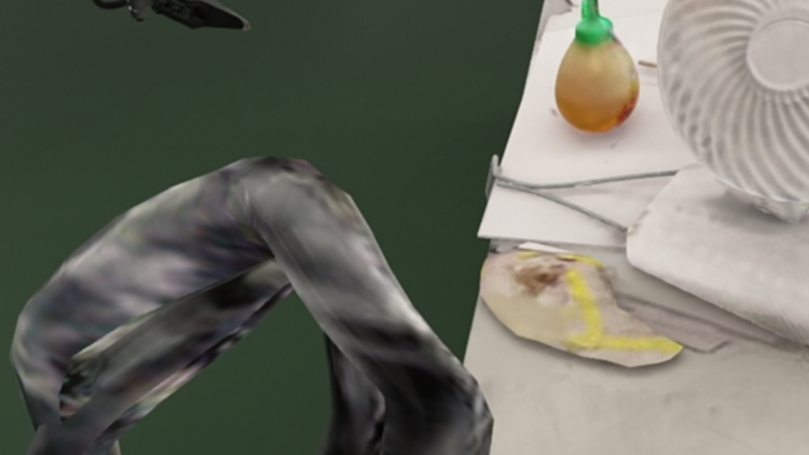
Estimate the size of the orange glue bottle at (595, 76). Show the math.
Real size ≈ 6.9 cm
Edges: (592, 43), (601, 132)
Size in the image = √((601 − 592)² + (132 − 43)²) = 89 px
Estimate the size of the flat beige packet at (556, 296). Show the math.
Real size ≈ 11.4 cm
Edges: (481, 272), (651, 328)
Size in the image = √((651 − 481)² + (328 − 272)²) = 179 px
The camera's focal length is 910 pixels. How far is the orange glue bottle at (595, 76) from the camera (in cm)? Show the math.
Distance from the camera = focal length × real size / size in the image = 910 × 6.9 / 89 = 70.6 cm
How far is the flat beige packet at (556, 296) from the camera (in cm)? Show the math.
Distance from the camera = focal length × real size / size in the image = 910 × 11.4 / 179 = 58.0 cm
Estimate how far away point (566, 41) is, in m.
0.806
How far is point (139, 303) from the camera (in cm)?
17.8
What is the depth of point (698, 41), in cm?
50.1
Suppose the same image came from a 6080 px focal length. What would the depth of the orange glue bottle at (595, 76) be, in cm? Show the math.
Distance from the camera = focal length × real size / size in the image = 6080 × 6.9 / 89 = 471.4 cm
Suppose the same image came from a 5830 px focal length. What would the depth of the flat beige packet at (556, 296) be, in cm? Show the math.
Distance from the camera = focal length × real size / size in the image = 5830 × 11.4 / 179 = 371.3 cm
